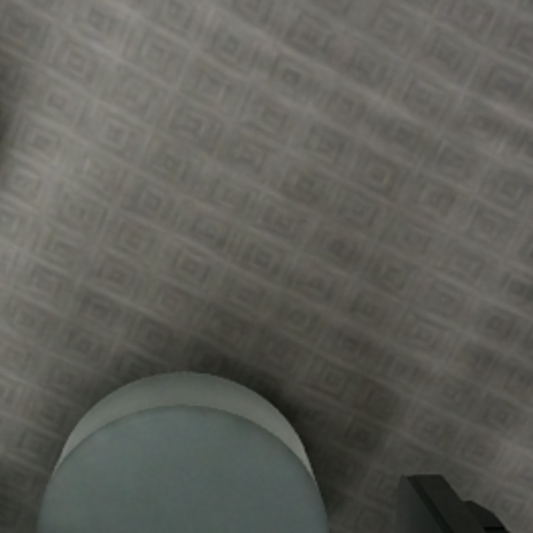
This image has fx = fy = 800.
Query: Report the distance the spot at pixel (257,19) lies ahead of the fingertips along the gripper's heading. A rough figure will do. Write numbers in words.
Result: One centimetre.
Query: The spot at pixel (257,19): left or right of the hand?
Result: Right.
